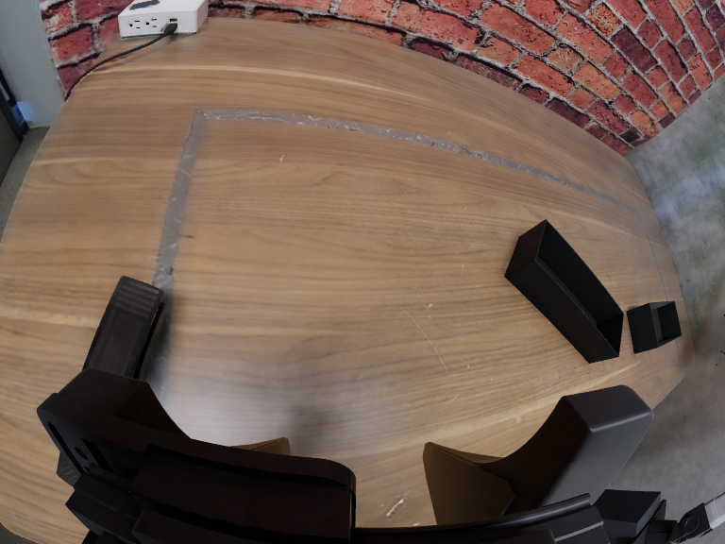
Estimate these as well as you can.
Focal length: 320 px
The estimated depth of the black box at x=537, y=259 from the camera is 15 inches.
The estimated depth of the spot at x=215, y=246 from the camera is 10 inches.
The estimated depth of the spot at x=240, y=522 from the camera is 1 inch.
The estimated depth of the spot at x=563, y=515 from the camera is 1 inch.
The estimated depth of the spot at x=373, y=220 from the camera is 13 inches.
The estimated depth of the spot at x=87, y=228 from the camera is 9 inches.
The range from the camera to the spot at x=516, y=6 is 15 inches.
